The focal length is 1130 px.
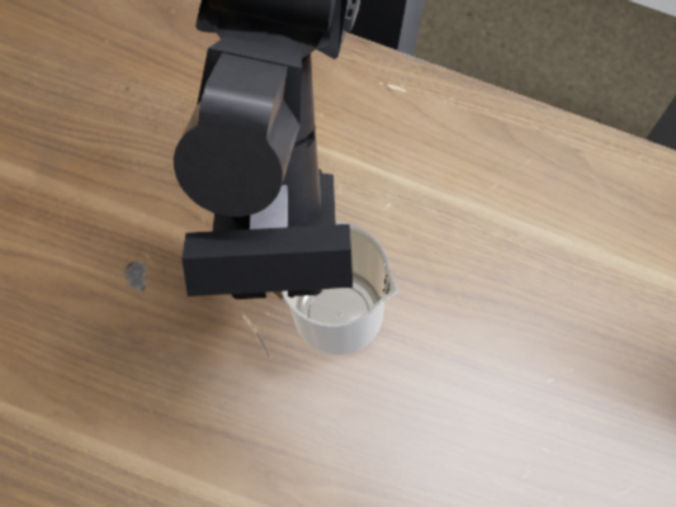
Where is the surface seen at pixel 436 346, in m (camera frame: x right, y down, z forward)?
(0.076, 0.071, 0.862)

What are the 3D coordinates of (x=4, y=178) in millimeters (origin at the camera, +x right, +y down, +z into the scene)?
(-263, -59, 893)

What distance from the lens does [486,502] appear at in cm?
82.3

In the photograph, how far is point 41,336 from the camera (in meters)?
0.851

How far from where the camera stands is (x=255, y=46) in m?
0.597

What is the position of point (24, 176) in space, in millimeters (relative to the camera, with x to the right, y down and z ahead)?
(-247, -61, 895)

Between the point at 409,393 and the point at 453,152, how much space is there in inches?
8.05

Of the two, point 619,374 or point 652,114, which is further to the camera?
point 652,114

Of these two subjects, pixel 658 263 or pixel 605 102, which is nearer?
pixel 658 263

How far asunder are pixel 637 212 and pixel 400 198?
0.192 meters

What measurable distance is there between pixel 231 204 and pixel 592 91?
145.7 cm

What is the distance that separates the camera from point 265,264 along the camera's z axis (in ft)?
1.979

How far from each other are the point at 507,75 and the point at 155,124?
1.133m

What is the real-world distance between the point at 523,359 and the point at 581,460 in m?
0.087

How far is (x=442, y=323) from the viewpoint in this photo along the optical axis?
0.869 m

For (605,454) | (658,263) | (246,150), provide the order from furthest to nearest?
(658,263) > (605,454) > (246,150)

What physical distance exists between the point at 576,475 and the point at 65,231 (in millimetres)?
431

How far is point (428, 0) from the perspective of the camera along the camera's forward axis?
1.983 meters

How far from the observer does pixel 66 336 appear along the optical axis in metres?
0.852

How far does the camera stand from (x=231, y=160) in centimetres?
57.3

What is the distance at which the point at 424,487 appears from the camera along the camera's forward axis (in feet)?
2.707

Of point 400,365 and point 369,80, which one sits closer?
point 400,365

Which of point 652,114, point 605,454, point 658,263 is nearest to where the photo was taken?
point 605,454
